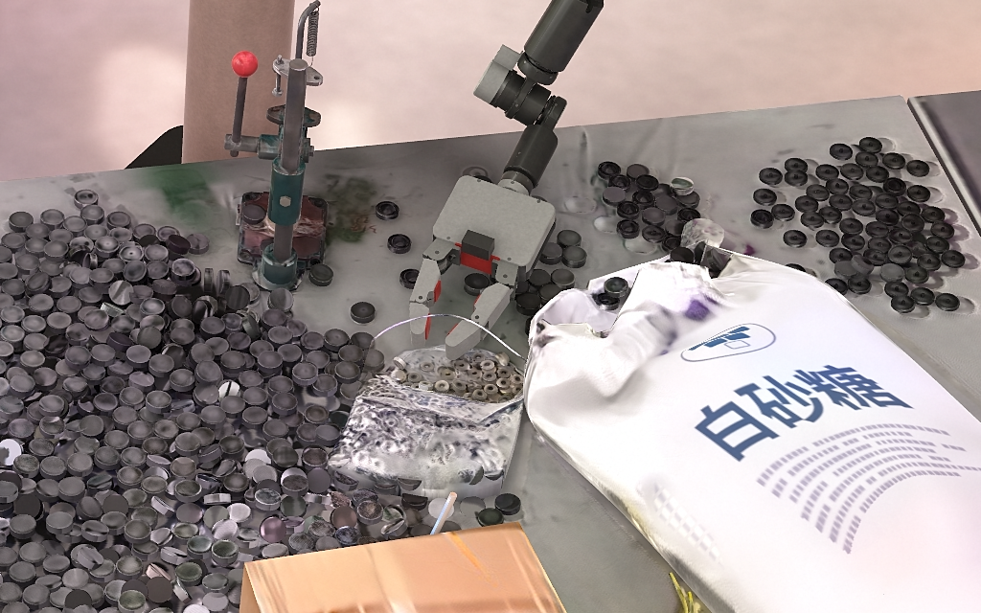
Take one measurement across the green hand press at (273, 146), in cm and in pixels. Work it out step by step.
Real span ~ 12.2 cm
Opposite edges: (224, 148), (314, 145)
Apparent span = sqrt((314 - 224)**2 + (148 - 145)**2) = 90 px
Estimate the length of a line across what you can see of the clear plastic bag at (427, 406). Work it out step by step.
Real span ~ 22.4 cm
Opposite edges: (359, 384), (517, 436)
Apparent span = sqrt((517 - 359)**2 + (436 - 384)**2) = 166 px
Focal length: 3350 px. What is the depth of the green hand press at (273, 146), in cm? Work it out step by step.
Depth = focal length * real span / apparent span = 3350 * 12.2 / 90 = 454.1 cm
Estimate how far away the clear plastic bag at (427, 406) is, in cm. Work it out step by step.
Depth = focal length * real span / apparent span = 3350 * 22.4 / 166 = 452.0 cm
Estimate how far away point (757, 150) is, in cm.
493.4
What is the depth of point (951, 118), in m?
5.044
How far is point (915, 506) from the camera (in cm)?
413.4
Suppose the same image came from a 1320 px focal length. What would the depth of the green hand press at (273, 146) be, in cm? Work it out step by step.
Depth = focal length * real span / apparent span = 1320 * 12.2 / 90 = 178.9 cm
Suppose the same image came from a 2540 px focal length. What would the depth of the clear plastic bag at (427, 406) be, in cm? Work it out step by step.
Depth = focal length * real span / apparent span = 2540 * 22.4 / 166 = 342.7 cm
